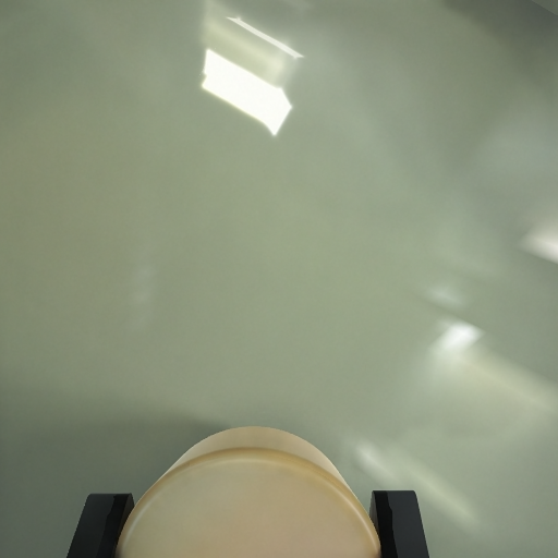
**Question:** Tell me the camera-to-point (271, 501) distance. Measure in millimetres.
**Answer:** It's about 92mm away.

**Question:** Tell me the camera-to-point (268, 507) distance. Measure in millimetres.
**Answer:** It's about 92mm away.

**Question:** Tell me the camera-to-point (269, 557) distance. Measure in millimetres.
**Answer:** It's about 92mm away.

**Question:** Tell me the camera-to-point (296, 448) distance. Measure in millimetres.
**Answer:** It's about 100mm away.

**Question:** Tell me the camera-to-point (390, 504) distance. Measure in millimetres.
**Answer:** It's about 100mm away.

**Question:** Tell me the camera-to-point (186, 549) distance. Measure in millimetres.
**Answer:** It's about 92mm away.

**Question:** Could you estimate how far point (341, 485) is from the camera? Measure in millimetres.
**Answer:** Close to 93mm.

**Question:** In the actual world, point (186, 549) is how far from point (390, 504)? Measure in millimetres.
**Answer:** approx 35mm

